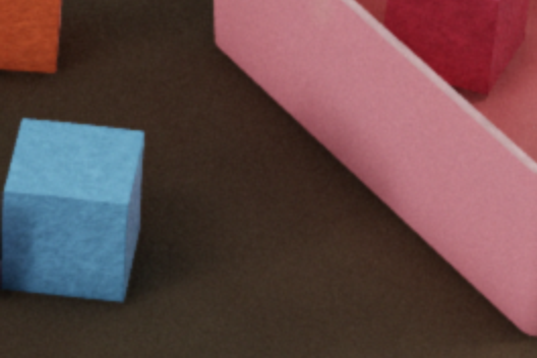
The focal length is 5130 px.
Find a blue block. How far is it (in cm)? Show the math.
Pixel: (84, 204)
Endpoints: (62, 294), (80, 124)
Apparent size = sqrt((80 - 62)**2 + (294 - 124)**2) = 171 px
Physical size ~ 8.6 cm
Depth = focal length * physical size / apparent size = 5130 * 8.6 / 171 = 258.0 cm
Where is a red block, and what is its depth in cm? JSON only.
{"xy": [472, 27], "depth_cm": 270.5}
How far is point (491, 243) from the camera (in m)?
2.562
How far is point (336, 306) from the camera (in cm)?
256.7
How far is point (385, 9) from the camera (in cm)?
278.8
